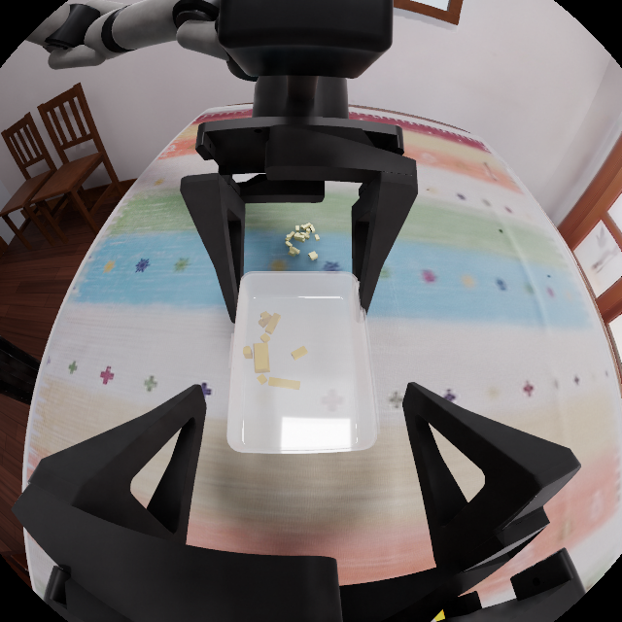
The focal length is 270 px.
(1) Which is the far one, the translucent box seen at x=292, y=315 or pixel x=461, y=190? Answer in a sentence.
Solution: Comparing pixel x=461, y=190 and the translucent box seen at x=292, y=315, the more distant object is pixel x=461, y=190.
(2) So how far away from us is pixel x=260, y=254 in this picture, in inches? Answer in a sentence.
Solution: From where the picture was taken, pixel x=260, y=254 is about 12.3 in away.
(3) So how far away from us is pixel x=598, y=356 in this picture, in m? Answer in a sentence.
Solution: From where the picture was taken, pixel x=598, y=356 is about 0.257 m away.
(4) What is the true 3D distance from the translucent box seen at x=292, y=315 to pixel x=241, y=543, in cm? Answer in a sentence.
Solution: Between the translucent box seen at x=292, y=315 and pixel x=241, y=543, the distance is 20.1 cm.
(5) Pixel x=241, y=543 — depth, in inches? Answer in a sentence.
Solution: Relative to the camera, pixel x=241, y=543 sits at a depth of 6.4 in.
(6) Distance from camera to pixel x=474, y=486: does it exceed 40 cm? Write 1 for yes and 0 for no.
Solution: 0
